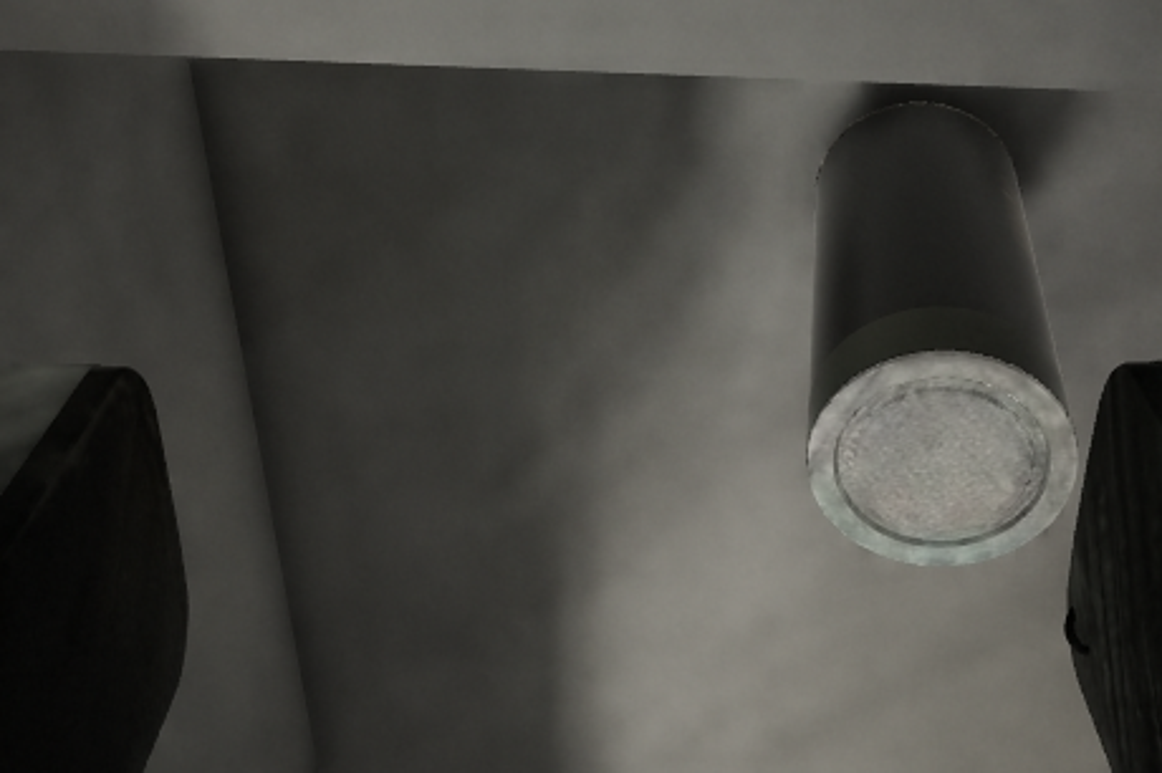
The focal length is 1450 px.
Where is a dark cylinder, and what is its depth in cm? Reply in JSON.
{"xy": [900, 236], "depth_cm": 24.0}
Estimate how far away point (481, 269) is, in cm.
31.8
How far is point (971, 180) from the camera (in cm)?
25.8
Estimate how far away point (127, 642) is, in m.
0.077
